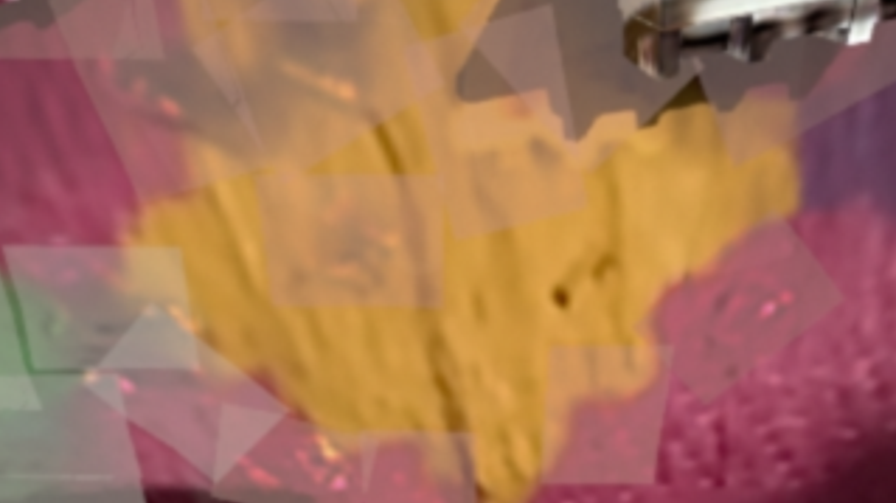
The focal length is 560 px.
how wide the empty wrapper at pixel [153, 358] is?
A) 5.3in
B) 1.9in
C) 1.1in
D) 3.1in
C
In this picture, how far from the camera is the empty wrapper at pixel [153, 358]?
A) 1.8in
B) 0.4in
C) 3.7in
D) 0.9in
C
